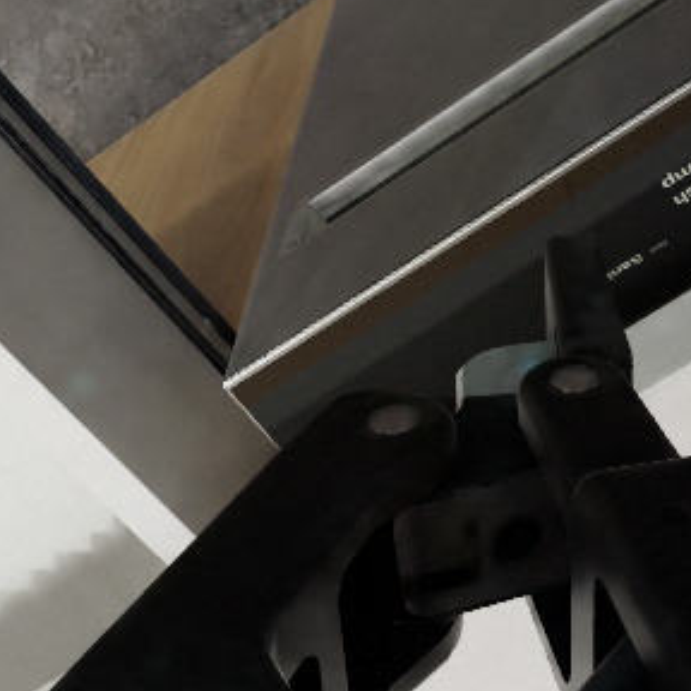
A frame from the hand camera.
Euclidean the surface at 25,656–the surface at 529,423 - 0.434 meters
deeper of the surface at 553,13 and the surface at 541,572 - the surface at 553,13
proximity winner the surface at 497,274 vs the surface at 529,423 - the surface at 529,423
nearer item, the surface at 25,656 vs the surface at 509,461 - the surface at 509,461
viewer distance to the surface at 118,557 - 0.496 meters
